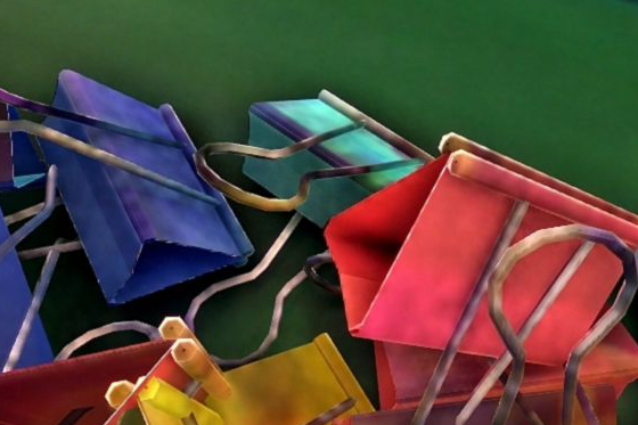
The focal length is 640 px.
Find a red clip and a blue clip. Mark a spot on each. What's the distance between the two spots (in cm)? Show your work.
Red clip: at (399, 267), depth ≈ 7.5 cm
Blue clip: at (115, 172), depth ≈ 10.9 cm
Offset across the image ≈ 5.1 cm
Depth offset = 10.9 - 7.5 = 3.4 cm
Total distance = √(offset across the image² + depth offset²) = √(5.1² + 3.4²) = 6.1 cm
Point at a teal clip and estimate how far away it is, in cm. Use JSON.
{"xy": [303, 163], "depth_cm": 12.4}
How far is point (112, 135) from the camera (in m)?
0.116
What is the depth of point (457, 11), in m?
0.171
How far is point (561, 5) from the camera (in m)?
0.175
